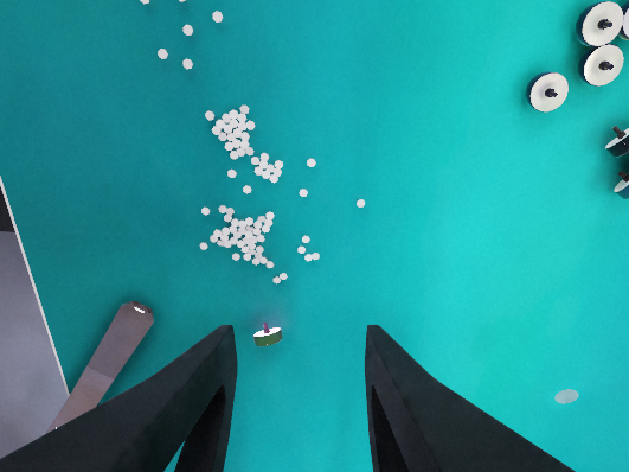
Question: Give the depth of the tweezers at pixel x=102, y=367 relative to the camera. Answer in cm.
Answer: 14.2cm

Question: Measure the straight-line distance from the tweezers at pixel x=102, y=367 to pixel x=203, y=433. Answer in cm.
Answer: 6.4cm

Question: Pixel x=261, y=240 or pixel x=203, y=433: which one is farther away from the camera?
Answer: pixel x=261, y=240

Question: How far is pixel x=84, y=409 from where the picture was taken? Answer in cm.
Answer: 14.8cm

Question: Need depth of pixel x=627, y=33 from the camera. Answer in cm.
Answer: 9.9cm

